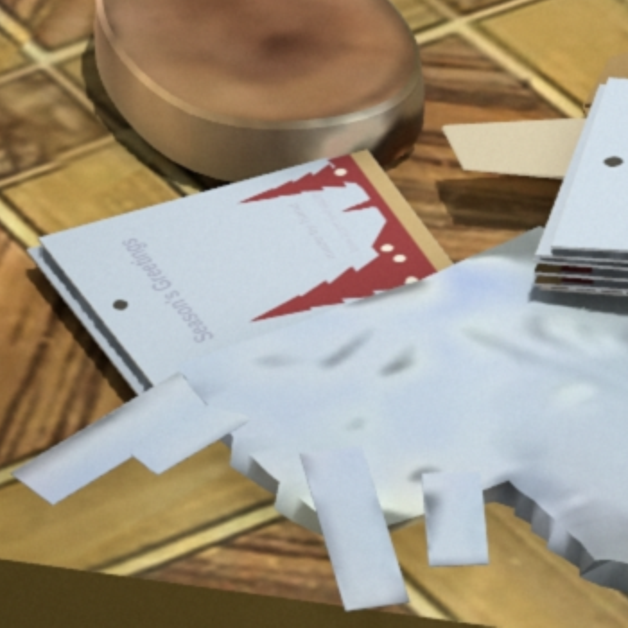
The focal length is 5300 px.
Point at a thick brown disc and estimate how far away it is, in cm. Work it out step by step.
Position in the image: (223, 81)
Edges: (96, 66), (412, 31)
Size in the image = sqrt((412 - 96)^2 + (66 - 31)^2) = 318 px
Physical size: about 7.2 cm
Depth = focal length * physical size / size in the image = 5300 * 7.2 / 318 = 120.0 cm
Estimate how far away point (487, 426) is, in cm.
108.5
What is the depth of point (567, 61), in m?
1.220
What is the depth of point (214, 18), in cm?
120.0
